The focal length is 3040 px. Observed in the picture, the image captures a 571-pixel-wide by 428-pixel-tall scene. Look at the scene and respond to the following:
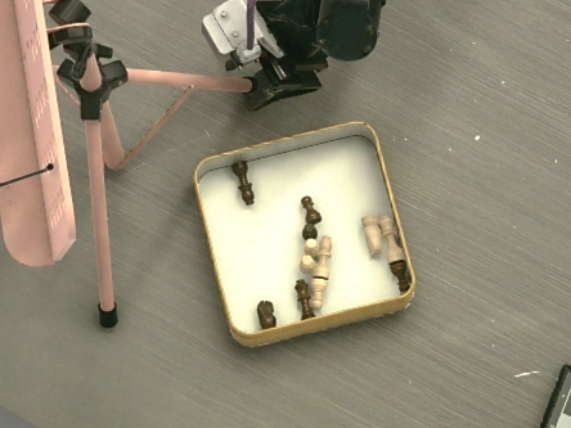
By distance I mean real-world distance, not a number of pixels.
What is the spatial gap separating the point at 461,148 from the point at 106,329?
39.1 centimetres

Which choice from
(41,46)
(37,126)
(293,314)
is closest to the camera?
(41,46)

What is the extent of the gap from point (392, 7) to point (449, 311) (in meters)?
0.315

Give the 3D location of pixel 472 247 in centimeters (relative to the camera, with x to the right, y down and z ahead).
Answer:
(18.3, 3.3, 296.8)

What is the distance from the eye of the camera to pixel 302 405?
9.631 ft

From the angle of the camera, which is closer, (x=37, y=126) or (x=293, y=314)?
(x=37, y=126)

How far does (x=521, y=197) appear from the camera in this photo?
297.9cm

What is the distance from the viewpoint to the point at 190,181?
2.990 metres

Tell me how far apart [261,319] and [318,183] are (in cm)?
15.0

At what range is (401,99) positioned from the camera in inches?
118.31

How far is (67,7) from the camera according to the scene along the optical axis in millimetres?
2498

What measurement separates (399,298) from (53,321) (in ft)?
1.118

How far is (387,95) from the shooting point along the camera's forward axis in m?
3.006

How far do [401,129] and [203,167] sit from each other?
201 mm

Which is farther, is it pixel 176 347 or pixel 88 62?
pixel 176 347

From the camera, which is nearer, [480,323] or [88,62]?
[88,62]

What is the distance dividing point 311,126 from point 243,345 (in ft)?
0.753

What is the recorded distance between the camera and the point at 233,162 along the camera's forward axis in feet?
9.772

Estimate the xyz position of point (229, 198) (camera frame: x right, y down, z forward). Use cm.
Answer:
(-5.5, -1.5, 297.8)

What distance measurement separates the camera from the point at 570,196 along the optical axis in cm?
297.8

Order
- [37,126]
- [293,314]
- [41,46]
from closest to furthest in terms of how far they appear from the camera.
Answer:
1. [41,46]
2. [37,126]
3. [293,314]

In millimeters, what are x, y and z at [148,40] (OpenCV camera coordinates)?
(-136, -173, 3025)

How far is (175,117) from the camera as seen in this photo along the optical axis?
118.34 inches
